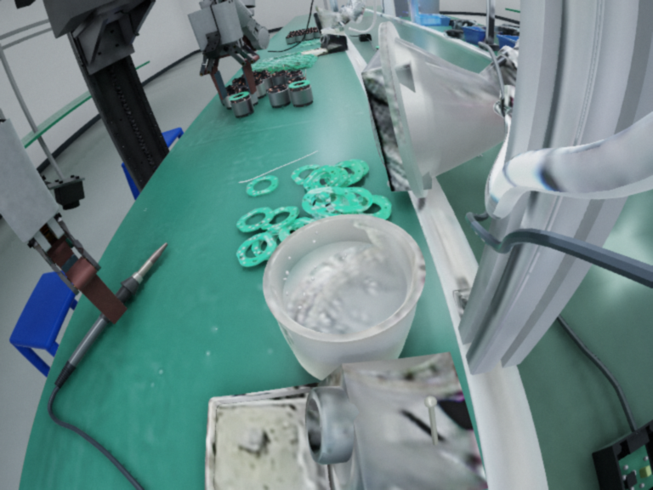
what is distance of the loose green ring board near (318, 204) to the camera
317 millimeters
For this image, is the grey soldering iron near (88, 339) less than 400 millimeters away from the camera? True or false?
true
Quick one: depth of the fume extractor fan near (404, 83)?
220 millimeters
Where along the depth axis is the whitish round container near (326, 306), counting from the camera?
179 millimeters
